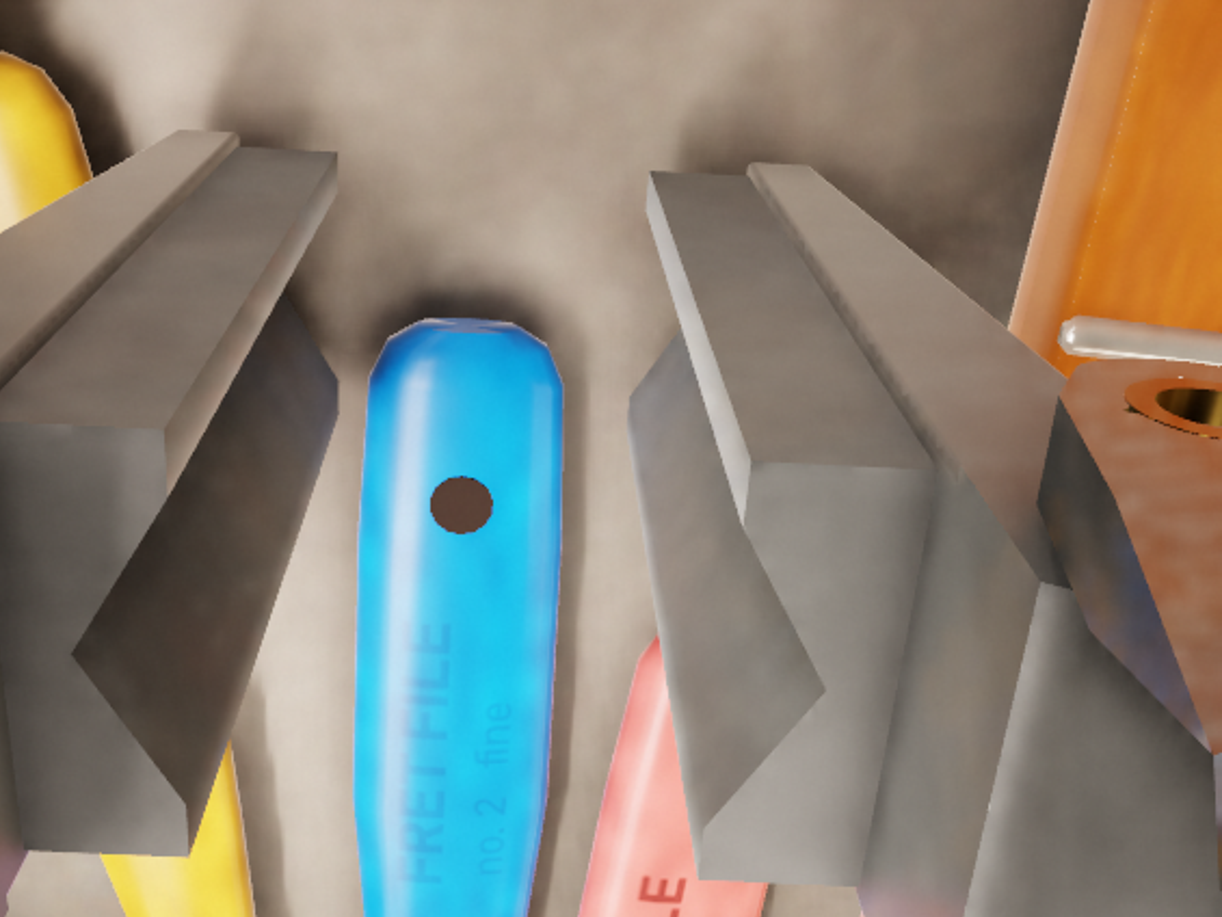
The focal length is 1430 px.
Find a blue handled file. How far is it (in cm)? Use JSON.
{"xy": [450, 801], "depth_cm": 12.8}
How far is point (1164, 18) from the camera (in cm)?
8.2
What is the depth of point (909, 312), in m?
0.074
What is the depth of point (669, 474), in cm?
9.5
